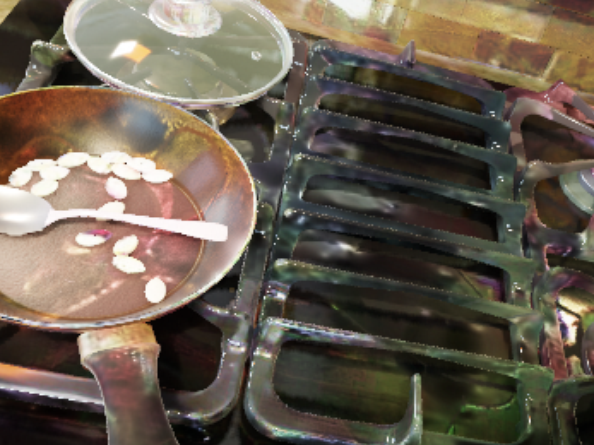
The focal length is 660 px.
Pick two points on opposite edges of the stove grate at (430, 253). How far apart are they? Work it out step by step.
Real size ≈ 20.9 cm
Edge pixels: (274, 230), (535, 269)
Size in pixels = √((535 − 274)² + (269 − 230)²) = 264 px
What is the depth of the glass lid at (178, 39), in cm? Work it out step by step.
Real size ≈ 19.1 cm
Edge pixels: (68, 7), (288, 71)
Size in pixels = √((288 − 68)² + (71 − 7)²) = 229 px
Distance from the camera = focal length × real size / size in pixels = 660 × 19.1 / 229 = 55.0 cm
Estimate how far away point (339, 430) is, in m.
0.413
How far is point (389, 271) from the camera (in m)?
0.549
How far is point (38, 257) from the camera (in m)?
0.403
